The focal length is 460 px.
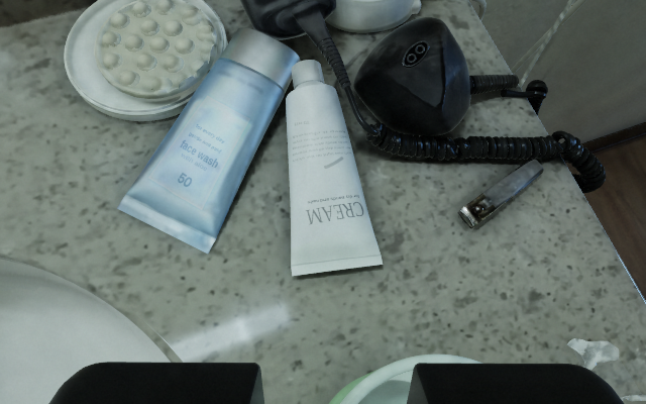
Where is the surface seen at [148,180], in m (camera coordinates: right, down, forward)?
(-0.090, -0.011, 0.240)

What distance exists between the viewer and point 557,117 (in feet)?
2.916

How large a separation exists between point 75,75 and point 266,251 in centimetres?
14.7

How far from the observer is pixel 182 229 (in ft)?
0.776

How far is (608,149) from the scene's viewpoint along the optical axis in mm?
1249

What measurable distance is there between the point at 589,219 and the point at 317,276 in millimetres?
152

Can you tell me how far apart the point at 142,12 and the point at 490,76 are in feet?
0.670

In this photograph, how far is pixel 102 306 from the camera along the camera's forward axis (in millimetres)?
330

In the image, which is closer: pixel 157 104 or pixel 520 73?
pixel 157 104

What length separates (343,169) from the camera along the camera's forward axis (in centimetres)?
23.2

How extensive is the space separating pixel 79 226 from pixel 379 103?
0.555ft

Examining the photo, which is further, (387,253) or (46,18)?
(46,18)

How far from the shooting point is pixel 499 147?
24.9 centimetres

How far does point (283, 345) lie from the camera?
221 millimetres

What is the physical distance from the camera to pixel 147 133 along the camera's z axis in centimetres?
25.8

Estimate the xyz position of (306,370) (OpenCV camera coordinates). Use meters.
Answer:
(-0.008, 0.079, 0.218)

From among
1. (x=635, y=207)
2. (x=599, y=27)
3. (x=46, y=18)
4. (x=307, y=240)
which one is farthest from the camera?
(x=635, y=207)

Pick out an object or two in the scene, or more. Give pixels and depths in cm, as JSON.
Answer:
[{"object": "metal nail clipper", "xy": [472, 213], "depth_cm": 24.0}, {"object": "white tube", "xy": [318, 203], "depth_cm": 22.9}, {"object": "light blue tube", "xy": [212, 154], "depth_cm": 23.8}]
